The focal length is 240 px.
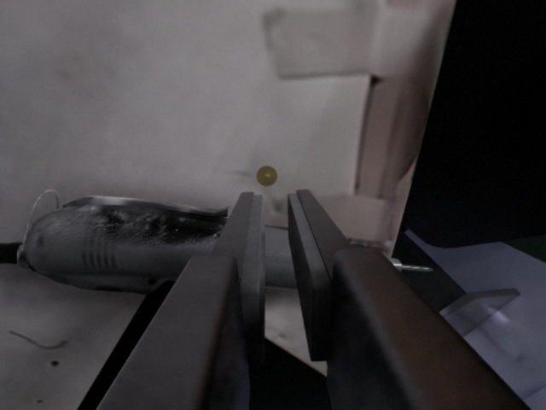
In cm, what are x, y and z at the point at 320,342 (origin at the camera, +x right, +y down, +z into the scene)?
(0.8, 2.4, 4.2)

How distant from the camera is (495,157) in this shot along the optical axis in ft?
1.627

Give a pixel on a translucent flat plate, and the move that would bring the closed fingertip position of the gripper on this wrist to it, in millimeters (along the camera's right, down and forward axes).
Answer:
[461, 313], offset (447, 253, 491)

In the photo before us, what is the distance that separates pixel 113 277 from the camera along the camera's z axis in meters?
0.127

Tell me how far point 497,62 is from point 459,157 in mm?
169

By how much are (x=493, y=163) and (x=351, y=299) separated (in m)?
0.654

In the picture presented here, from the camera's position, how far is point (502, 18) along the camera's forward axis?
409mm

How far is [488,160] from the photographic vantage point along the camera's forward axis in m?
0.498

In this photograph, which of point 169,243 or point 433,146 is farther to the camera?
point 433,146

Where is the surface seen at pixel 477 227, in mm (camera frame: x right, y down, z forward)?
(465, 51, 554)

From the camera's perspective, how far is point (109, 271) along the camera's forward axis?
123 millimetres

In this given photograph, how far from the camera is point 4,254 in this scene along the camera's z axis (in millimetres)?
126

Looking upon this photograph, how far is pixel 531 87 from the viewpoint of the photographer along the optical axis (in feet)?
1.439

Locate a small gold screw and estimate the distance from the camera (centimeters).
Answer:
(268, 178), 13.5 centimeters

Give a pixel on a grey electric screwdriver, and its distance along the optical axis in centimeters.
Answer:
[98, 234], 11.8 centimeters

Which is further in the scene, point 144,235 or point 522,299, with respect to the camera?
point 522,299

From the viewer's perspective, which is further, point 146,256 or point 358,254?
point 146,256

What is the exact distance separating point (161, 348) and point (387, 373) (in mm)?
20

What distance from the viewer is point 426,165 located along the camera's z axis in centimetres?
49.8

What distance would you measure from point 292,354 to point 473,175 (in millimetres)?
557
